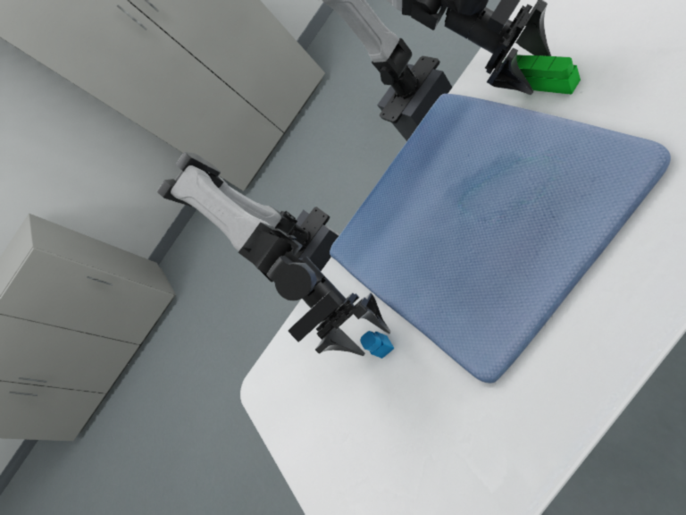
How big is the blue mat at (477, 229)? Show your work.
Real size ≈ 44.7 cm
Edge pixels: (406, 320), (565, 118)
Size in pixels = √((565 − 406)² + (320 − 118)²) = 257 px
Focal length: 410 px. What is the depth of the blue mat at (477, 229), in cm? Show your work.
Depth = focal length × real size / size in pixels = 410 × 44.7 / 257 = 71.3 cm
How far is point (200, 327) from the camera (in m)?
2.428
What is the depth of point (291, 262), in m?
0.664
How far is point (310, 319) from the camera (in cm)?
62.9
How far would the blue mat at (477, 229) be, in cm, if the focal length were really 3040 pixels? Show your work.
Depth = focal length × real size / size in pixels = 3040 × 44.7 / 257 = 528.7 cm
